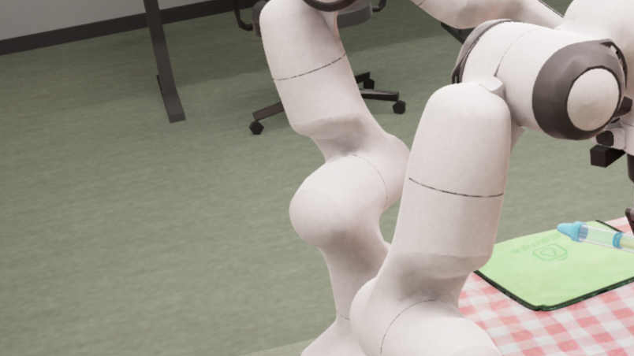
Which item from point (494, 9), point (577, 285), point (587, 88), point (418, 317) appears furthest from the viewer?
point (577, 285)

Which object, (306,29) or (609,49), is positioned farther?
(306,29)

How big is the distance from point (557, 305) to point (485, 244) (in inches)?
32.51

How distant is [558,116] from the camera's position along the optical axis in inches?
54.42

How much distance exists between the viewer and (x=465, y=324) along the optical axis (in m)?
1.44

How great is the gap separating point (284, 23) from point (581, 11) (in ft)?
1.71

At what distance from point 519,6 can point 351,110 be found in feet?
0.94

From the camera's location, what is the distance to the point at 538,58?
140.5 centimetres

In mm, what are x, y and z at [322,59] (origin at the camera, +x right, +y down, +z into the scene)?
(7, -165, 1878)

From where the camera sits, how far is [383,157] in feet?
6.43

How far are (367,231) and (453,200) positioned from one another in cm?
50.9

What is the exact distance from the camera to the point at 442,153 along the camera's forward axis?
141.1cm

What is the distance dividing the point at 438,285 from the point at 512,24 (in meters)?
0.30

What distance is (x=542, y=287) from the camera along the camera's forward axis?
7.544 feet

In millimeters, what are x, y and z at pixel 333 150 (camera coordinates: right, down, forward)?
(24, -40, 1982)

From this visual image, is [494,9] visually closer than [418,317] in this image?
No

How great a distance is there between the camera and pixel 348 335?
79.48 inches

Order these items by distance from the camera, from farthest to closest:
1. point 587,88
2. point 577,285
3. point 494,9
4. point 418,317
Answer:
point 577,285 > point 494,9 > point 418,317 > point 587,88

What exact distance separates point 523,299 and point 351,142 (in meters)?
0.51

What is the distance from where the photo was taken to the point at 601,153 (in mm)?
1919

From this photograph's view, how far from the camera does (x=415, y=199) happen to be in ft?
4.72

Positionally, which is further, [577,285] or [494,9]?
[577,285]

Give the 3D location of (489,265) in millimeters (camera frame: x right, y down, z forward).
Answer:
(311, 157, 2411)
